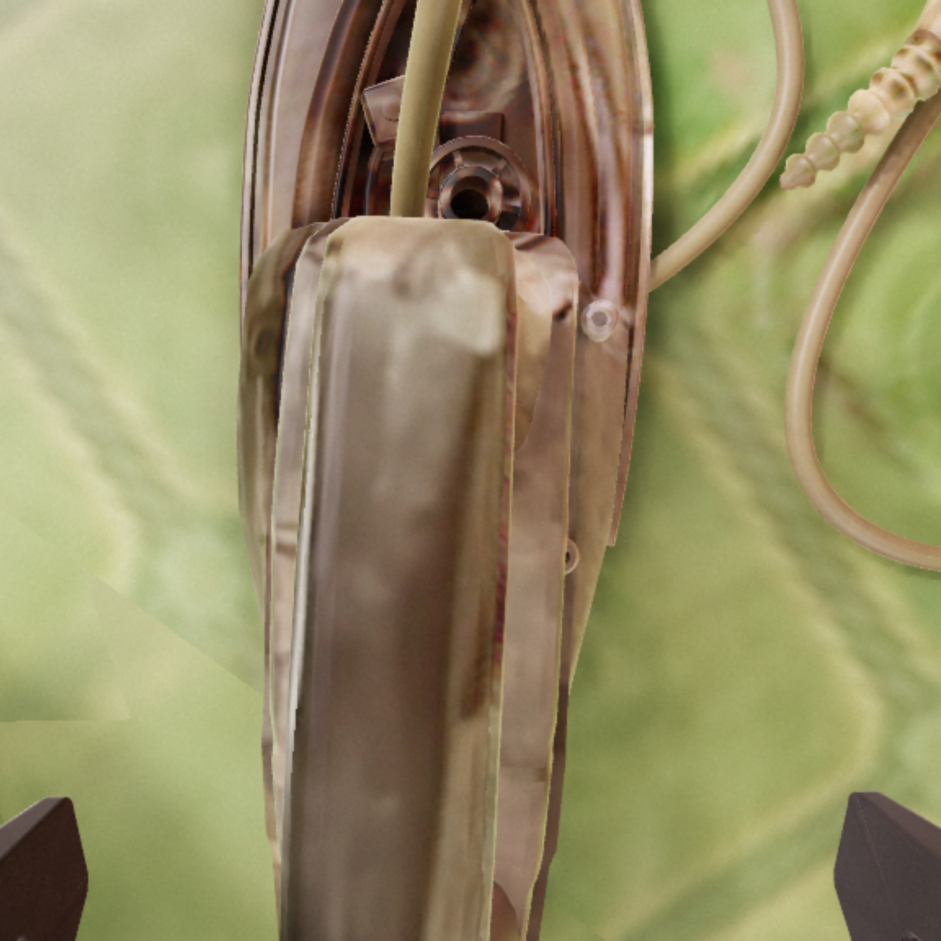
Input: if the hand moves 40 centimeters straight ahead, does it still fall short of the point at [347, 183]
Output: no
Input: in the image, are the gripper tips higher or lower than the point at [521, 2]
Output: lower
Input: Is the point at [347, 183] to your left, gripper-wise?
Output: yes
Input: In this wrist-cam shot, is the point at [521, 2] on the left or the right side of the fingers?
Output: right
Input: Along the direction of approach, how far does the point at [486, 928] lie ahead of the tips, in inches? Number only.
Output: 0.3
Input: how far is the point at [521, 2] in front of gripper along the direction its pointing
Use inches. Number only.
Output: 6.1
